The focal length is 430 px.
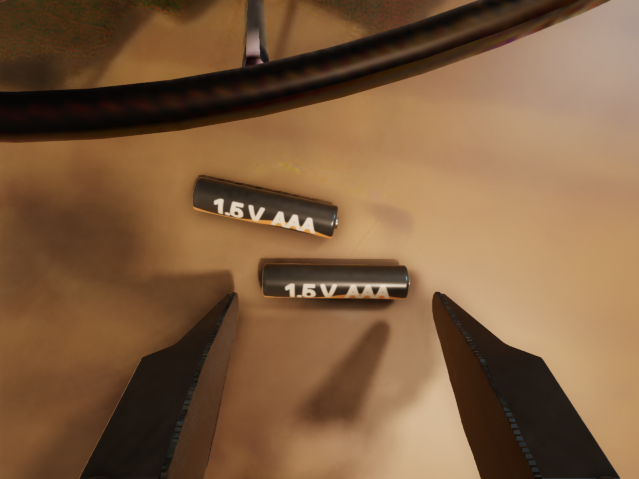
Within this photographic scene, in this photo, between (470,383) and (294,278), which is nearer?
(470,383)

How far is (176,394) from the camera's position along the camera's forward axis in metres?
0.08

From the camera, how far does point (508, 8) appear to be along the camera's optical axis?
39 mm

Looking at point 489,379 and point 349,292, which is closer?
point 489,379

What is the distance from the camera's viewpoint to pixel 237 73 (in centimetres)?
4.0

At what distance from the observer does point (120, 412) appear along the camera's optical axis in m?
0.07

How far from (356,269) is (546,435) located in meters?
0.07

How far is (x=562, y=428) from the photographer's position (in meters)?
0.07

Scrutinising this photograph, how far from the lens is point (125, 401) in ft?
0.25

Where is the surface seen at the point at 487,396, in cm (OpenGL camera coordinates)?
(3.2, -3.0, -8.2)

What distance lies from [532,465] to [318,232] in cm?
8.0

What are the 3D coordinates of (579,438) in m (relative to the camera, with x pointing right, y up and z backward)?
(0.043, -0.033, -0.070)

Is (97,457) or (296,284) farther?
(296,284)

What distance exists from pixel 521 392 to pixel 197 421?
0.06 meters

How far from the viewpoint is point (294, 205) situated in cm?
12.7

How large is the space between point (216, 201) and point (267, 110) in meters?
0.09

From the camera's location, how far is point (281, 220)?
0.417 ft
